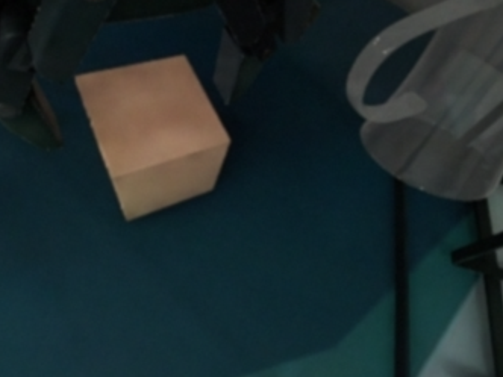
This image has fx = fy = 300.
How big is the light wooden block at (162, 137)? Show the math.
True size ~ 8.2 cm
Edge pixels: (135, 65), (185, 199)
Size in the image = sqrt((185 - 135)**2 + (199 - 65)**2) = 143 px
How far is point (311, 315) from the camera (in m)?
0.179
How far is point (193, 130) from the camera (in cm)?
14.7
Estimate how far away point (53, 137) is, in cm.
12.6
